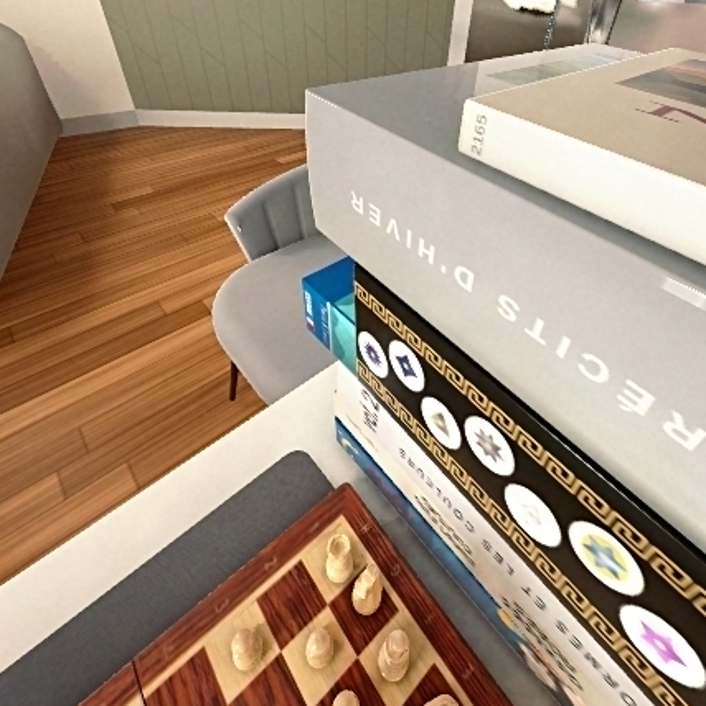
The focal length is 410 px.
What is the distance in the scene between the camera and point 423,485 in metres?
0.293

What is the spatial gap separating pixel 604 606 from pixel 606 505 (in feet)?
0.102

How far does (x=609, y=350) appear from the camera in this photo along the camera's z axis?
6.0 centimetres

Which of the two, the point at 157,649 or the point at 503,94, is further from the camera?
the point at 157,649

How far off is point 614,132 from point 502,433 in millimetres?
67

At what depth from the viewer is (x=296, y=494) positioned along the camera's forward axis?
1.214 ft

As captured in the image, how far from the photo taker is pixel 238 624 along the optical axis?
0.300m

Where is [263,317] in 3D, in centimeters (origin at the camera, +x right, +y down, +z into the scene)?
(-18.0, -10.2, 90.1)

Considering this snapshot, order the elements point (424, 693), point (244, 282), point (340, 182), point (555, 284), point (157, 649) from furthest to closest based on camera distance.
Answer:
point (244, 282), point (157, 649), point (424, 693), point (340, 182), point (555, 284)

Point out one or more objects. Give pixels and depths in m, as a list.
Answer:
- paperback (672, 164): 0.045 m

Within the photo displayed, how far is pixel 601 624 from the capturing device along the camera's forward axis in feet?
0.337

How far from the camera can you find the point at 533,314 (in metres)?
0.069

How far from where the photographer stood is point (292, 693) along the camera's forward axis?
0.922 feet

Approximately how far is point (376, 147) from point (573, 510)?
8.5 centimetres

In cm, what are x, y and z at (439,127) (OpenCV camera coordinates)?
(1.8, -4.9, 7.7)

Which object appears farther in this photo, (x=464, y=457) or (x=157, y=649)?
(x=157, y=649)

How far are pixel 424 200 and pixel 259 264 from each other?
3.221ft

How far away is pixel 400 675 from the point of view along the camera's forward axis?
0.898ft
